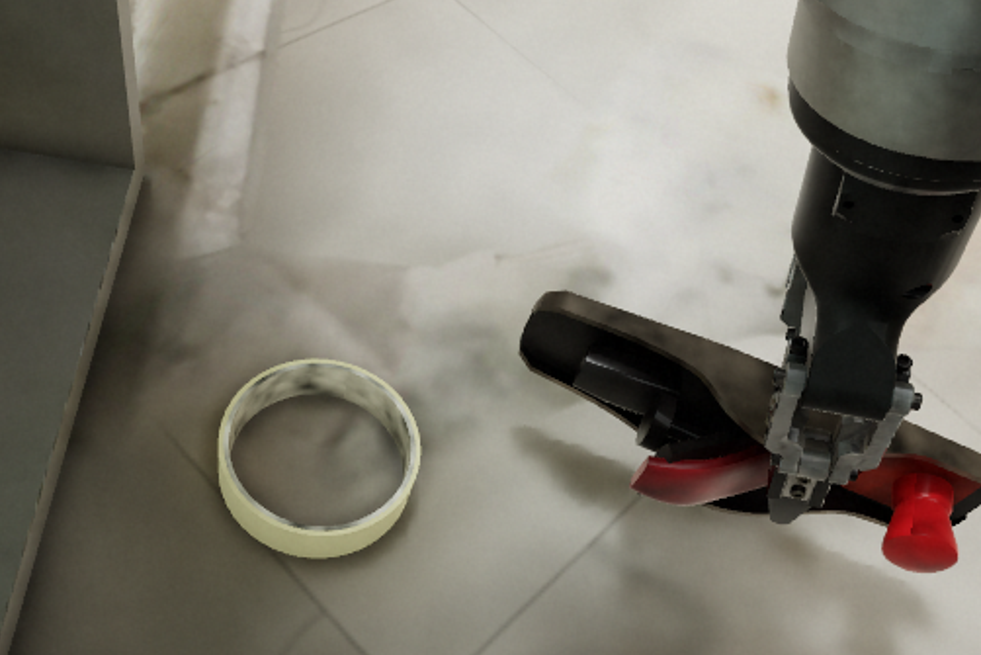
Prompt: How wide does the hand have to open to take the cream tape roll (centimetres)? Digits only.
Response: 8.1

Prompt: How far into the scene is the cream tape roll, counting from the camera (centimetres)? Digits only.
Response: 37.1

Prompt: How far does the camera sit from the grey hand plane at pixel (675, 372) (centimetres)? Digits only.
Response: 38.0

